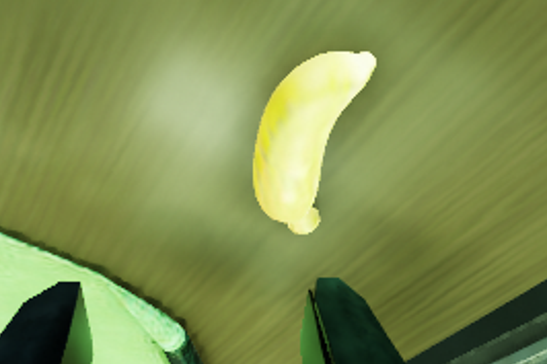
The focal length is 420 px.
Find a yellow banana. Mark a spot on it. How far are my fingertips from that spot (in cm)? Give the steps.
Where the fingertips would meet: at (193, 302), depth ≈ 10.6 cm
Yellow banana: at (280, 186), depth ≈ 11.9 cm
Forward = object depth − fingertip depth = 11.9 − 10.6 = 1.3 cm
Right of the fingertips ≈ 2.4 cm
Down from the fingertips ≈ -2.8 cm
Distance = √(forward² + right² + down²) = √(1.3² + 2.4² + (-2.8)²) = 3.9 cm
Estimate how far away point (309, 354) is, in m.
0.096
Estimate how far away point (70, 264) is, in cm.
16.5
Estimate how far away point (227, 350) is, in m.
0.206
